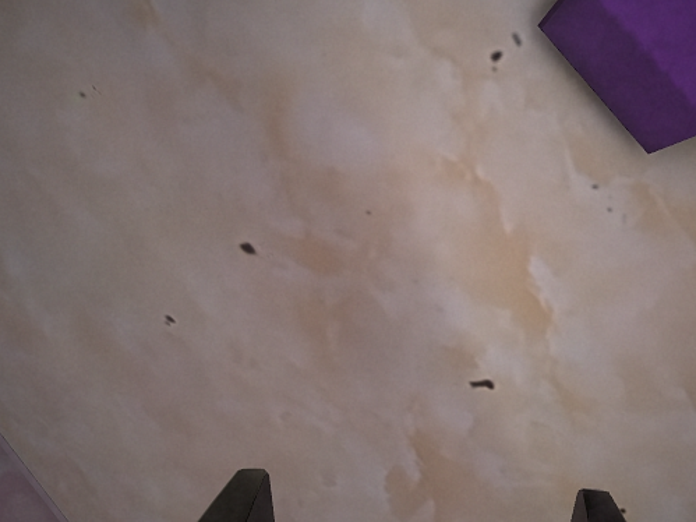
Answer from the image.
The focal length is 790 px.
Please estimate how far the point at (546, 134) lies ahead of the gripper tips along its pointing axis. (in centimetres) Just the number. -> 10.1
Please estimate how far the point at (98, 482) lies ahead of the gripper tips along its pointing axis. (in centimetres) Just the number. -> 16.8
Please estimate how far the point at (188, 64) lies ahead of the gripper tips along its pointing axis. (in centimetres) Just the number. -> 13.4
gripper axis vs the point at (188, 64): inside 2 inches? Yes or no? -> No.
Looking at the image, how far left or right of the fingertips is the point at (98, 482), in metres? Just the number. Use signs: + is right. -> -0.159
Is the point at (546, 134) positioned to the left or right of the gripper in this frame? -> right
